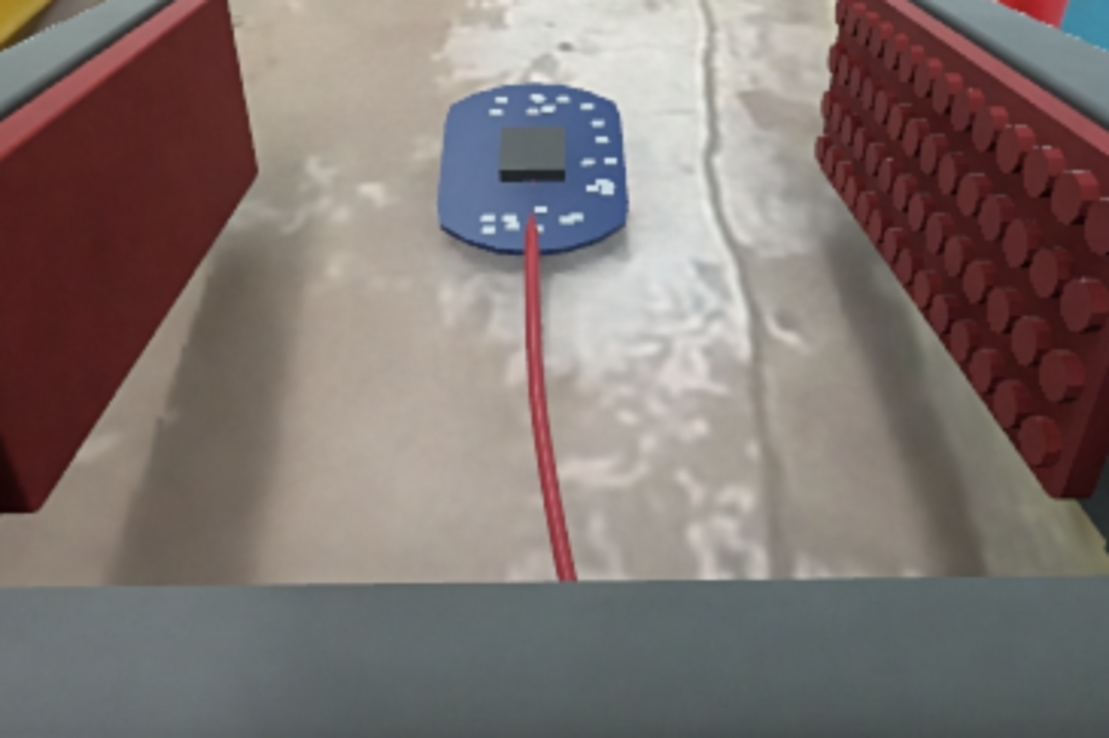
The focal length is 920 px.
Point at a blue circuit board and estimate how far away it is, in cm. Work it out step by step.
Location: (548, 174)
Opposite edges: (441, 168), (625, 168)
Span in pixels = 625 - 441 = 184 px
Real span ~ 2.3 cm
Distance = focal length * real span / span in pixels = 920 * 2.3 / 184 = 11.5 cm
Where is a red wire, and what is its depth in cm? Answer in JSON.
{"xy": [554, 508], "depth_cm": 8.4}
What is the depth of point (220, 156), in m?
0.09
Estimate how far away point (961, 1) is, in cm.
8.1
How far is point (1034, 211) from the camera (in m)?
0.06
